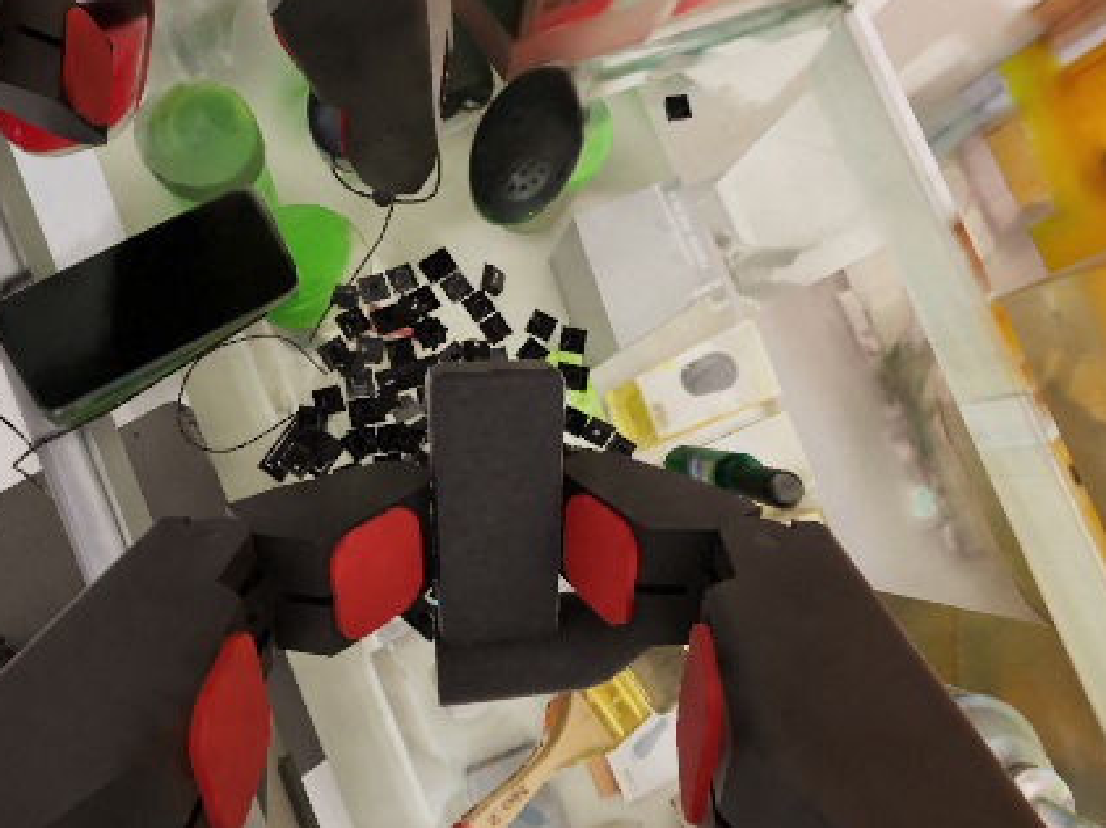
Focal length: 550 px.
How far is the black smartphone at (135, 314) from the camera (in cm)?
31.5
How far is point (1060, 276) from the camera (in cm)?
94.9
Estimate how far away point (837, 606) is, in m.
0.11
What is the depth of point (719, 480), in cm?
29.7
